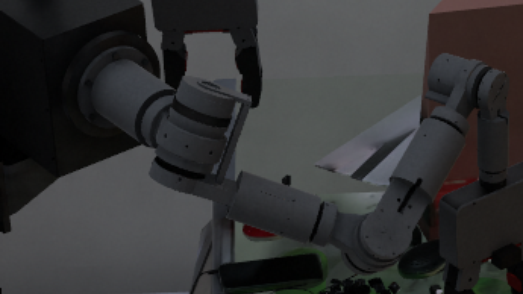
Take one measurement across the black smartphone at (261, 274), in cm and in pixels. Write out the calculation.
Real size ≈ 17.4 cm
Opposite edges: (220, 280), (322, 267)
Apparent size = √((322 − 220)² + (280 − 267)²) = 103 px
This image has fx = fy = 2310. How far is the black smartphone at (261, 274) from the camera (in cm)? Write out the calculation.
Distance from the camera = focal length × real size / apparent size = 2310 × 17.4 / 103 = 390.2 cm
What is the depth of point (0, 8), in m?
3.485
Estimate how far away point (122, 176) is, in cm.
510.9
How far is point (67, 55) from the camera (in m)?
3.441
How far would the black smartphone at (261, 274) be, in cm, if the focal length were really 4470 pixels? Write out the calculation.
Distance from the camera = focal length × real size / apparent size = 4470 × 17.4 / 103 = 755.1 cm
